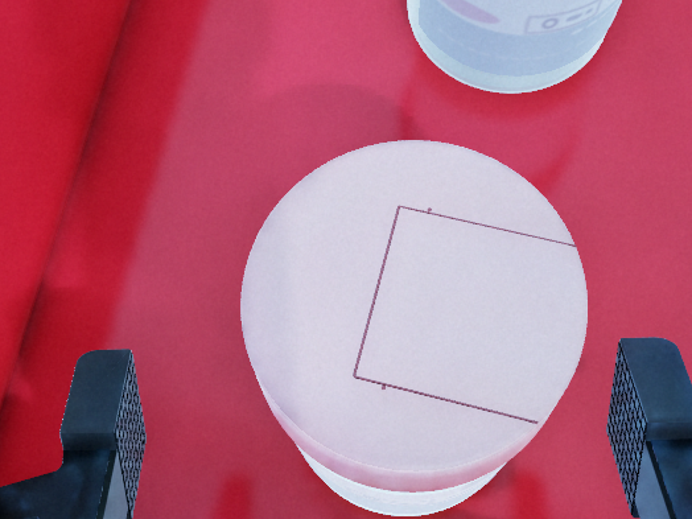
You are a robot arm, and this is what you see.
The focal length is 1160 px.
Say whether the surface at column 593, row 454 is less than 19 cm from the pincer tips.
yes
Is the surface at column 66, row 190 still farther away than 4 cm along the line the tool tip is pointing?
yes
Left or right of the gripper: the surface at column 66, row 190?
left
